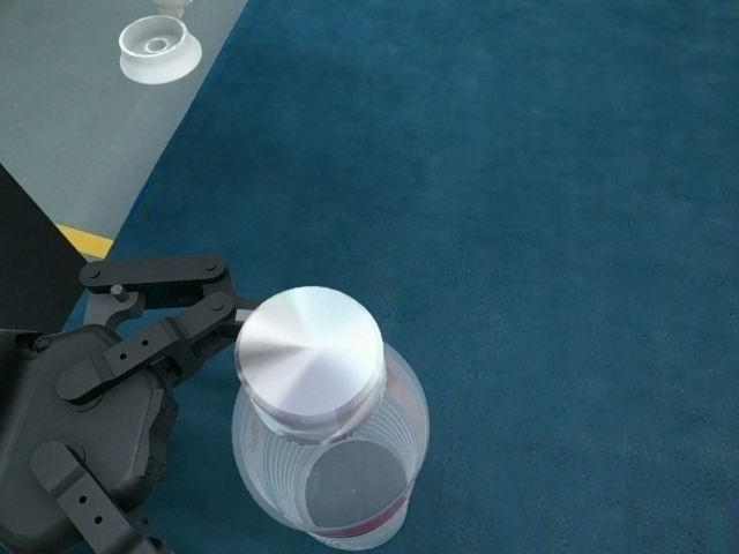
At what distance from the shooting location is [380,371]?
0.125 meters

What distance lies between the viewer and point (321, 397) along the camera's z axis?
0.120 metres

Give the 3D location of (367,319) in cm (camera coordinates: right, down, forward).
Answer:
(0.0, 1.0, 12.9)

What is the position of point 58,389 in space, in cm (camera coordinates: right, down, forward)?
(-11.1, 4.0, 20.2)

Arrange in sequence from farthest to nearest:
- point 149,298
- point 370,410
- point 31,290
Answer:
point 31,290, point 149,298, point 370,410

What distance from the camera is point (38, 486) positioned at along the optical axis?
7.62 inches

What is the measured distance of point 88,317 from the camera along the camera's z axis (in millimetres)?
232

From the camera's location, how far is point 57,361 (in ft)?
0.707

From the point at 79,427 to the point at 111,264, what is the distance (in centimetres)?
6.7

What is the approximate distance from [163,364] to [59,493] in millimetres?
65

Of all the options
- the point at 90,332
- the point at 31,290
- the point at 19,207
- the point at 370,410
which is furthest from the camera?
the point at 31,290

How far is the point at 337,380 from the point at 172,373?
13.9 centimetres

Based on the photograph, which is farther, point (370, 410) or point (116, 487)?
point (116, 487)

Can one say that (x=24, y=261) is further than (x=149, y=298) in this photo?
Yes

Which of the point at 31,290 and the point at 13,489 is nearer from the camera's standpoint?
the point at 13,489

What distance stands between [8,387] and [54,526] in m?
0.053

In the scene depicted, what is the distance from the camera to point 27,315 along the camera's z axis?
1.706ft

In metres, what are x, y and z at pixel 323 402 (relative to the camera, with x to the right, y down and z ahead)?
(-0.010, 0.026, 0.120)

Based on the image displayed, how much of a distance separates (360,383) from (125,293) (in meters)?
0.149

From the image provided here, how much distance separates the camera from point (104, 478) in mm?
195

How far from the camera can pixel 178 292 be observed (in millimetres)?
250

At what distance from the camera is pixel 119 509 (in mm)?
187
